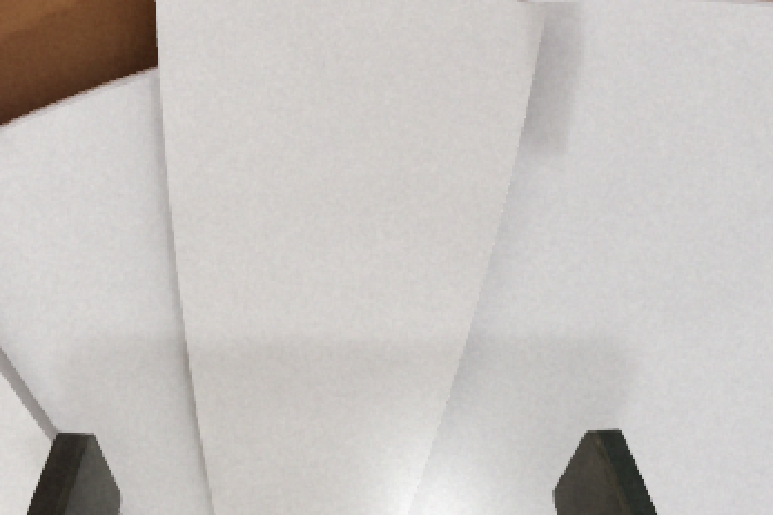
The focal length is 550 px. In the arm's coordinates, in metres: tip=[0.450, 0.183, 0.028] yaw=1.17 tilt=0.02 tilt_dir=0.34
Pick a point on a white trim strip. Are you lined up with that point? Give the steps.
White trim strip: at (319, 123)
Where the gripper would land: (340, 380)
Error right in the image: about -0.005 m
Error up in the image: about 0.053 m
Image right, in the arm's axes = (cos(yaw), sin(yaw)) = (cos(1.17), sin(1.17)) = (0.390, 0.921)
Image up, in the arm's axes = (-sin(yaw), cos(yaw)) = (-0.921, 0.390)
Move = error right * image right + error up * image up = -0.005 * (0.390, 0.921) + 0.053 * (-0.921, 0.390) = (-0.051, 0.016) m
Target = tip + move = (0.450, 0.183) + (-0.051, 0.016) = (0.399, 0.199) m
Length of the move = sqrt((-0.051)^2 + 0.016^2) = 0.053 m
Lined up (within 0.02 m)? 0.053 >= 0.02, so no
